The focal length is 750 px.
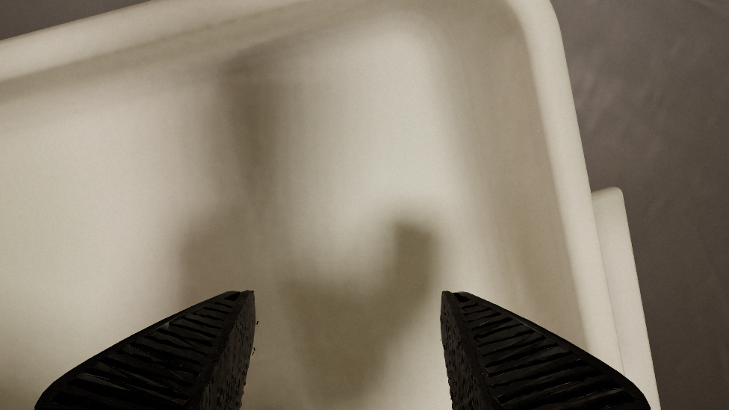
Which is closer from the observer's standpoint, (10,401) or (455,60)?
(455,60)

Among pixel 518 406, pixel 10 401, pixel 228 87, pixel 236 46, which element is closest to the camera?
pixel 518 406

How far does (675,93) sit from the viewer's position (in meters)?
0.28

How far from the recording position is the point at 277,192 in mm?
274

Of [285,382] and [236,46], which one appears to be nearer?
[236,46]

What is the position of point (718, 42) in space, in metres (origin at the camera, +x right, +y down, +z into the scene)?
(0.130, -0.060, 0.275)

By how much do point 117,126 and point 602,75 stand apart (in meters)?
0.18

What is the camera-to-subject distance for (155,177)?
0.887ft

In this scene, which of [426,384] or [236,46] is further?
[426,384]

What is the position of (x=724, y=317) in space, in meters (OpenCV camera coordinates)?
(0.144, 0.045, 0.300)

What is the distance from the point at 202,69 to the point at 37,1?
2.39 inches

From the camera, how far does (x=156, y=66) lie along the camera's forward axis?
0.24m

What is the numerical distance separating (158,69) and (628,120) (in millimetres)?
170

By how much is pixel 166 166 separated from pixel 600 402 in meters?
0.19

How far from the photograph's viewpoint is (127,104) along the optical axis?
0.864ft

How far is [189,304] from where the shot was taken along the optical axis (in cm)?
28.2

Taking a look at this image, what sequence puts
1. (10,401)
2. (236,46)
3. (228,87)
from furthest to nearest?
1. (10,401)
2. (228,87)
3. (236,46)

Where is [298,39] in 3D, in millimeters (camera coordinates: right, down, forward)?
(-23, -57, 257)

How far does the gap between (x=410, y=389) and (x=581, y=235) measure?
0.12 meters

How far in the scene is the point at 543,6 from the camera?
19.5cm

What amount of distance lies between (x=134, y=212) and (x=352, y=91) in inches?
3.58

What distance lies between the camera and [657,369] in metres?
0.30

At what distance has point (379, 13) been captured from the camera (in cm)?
25.3
